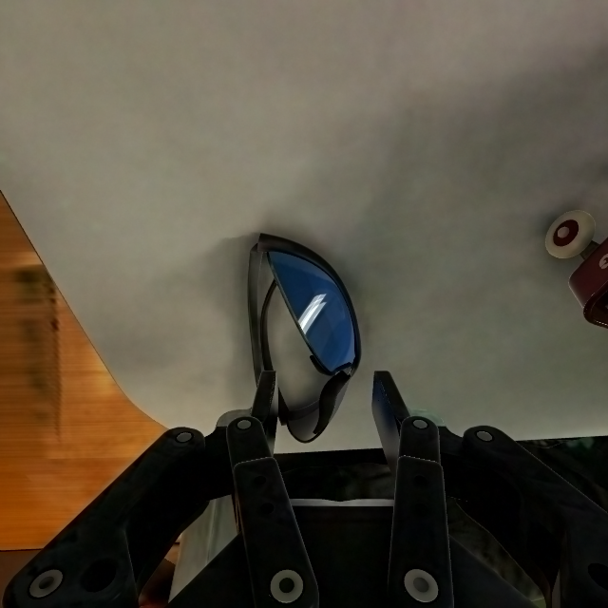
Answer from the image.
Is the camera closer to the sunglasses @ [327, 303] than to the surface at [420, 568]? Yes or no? No
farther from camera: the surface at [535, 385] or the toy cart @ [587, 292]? The surface at [535, 385]
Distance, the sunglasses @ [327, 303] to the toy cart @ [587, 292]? 10.3 centimetres
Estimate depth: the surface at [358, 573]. 7.9 centimetres
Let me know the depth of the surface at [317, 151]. 15.0 centimetres
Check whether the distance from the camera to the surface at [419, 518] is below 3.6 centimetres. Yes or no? No
